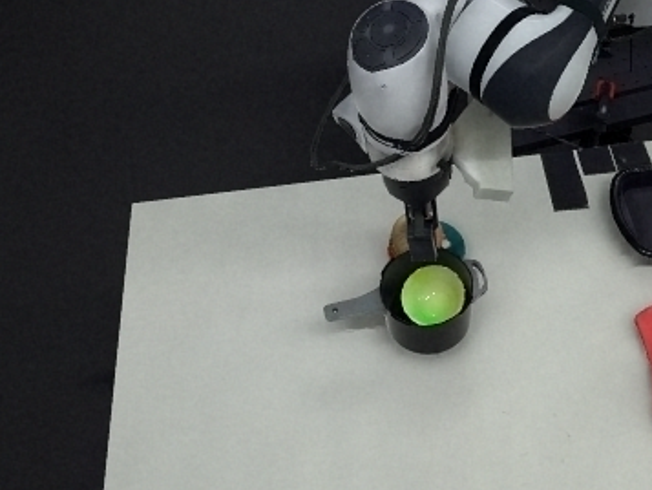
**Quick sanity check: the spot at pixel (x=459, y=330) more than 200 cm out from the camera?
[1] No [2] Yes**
[1] No

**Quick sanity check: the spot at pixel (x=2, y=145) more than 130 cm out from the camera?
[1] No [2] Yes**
[2] Yes

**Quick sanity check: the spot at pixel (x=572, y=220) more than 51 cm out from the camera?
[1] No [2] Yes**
[2] Yes

